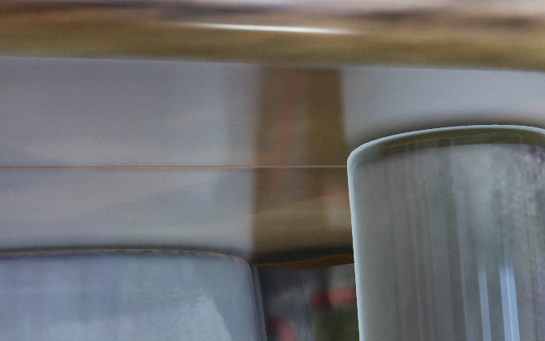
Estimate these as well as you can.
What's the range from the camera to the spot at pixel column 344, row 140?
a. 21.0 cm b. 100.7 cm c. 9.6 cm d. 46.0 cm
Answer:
a
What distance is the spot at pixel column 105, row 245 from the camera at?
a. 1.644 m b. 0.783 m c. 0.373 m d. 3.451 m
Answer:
c
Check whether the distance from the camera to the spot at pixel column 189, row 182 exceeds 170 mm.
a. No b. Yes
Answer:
b
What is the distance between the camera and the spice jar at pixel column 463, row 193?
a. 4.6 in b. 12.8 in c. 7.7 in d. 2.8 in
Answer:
c
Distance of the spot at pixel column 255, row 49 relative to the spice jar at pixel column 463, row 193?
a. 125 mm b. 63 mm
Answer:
b
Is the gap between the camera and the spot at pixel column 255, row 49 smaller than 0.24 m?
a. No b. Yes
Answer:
b
